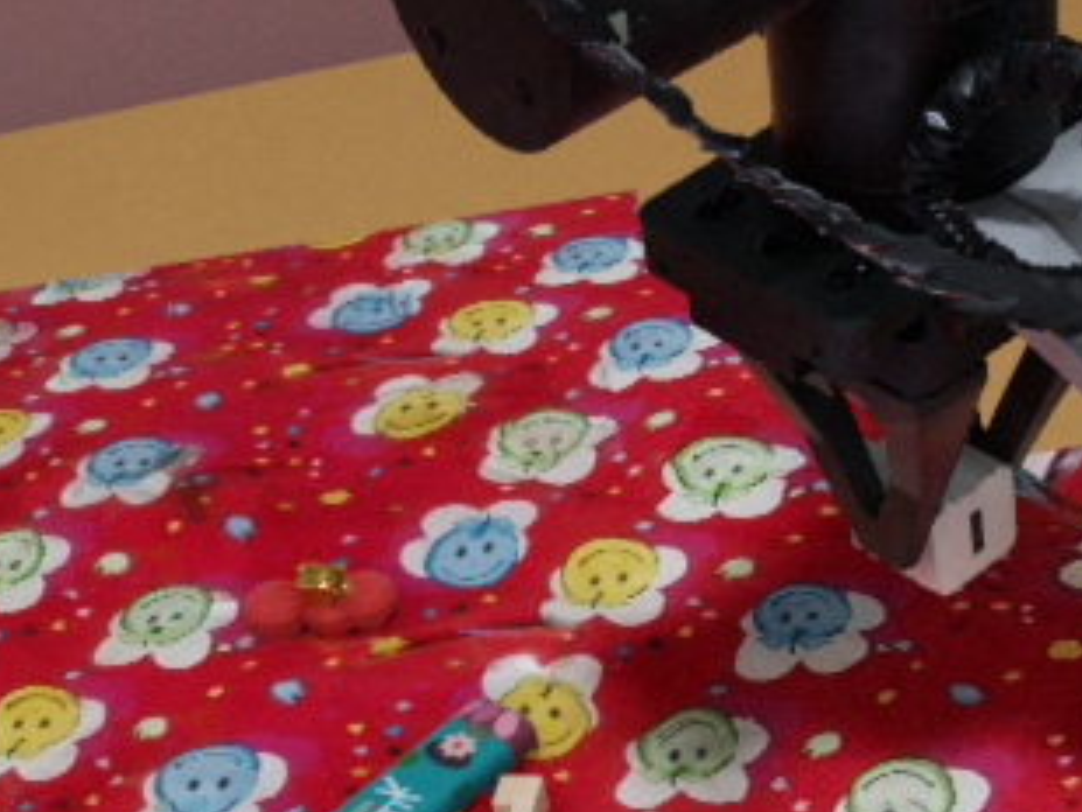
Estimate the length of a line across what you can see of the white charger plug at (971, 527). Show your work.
True size: about 3.3 cm
Opposite edges: (938, 594), (1004, 462)
Apparent size = sqrt((1004 - 938)^2 + (594 - 462)^2) = 148 px
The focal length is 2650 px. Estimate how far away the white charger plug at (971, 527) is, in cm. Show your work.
Depth = focal length * true size / apparent size = 2650 * 3.3 / 148 = 59.1 cm
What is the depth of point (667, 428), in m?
0.78
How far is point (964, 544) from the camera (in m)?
0.60
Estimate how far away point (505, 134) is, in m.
0.47
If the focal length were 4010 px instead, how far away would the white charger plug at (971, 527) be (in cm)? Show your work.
Depth = focal length * true size / apparent size = 4010 * 3.3 / 148 = 89.4 cm
